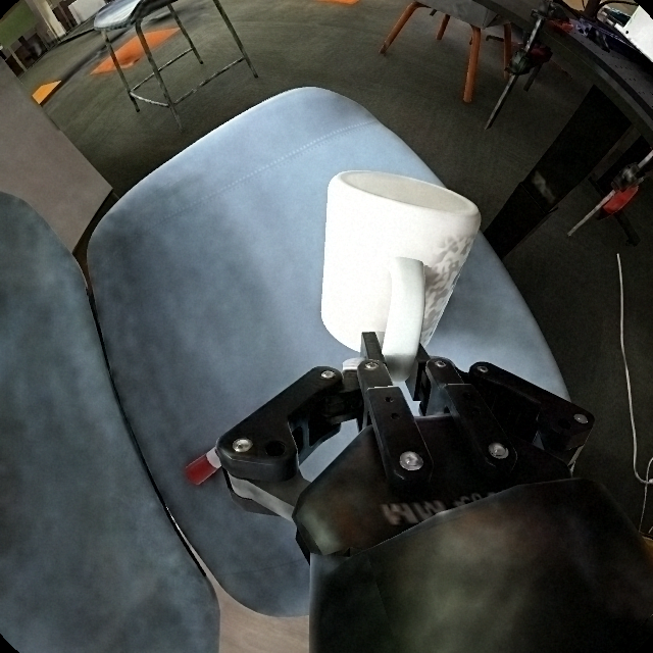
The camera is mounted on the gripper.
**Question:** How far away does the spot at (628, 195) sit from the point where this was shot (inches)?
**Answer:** 10.2 inches.

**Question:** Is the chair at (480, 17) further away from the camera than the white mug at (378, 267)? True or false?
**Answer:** True.

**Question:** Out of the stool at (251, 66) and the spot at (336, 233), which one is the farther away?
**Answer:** The stool at (251, 66).

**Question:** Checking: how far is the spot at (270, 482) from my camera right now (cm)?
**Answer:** 7.8 centimeters.

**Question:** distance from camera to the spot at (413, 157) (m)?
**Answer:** 0.303 meters.

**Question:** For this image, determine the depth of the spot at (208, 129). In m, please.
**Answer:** 1.081 meters.

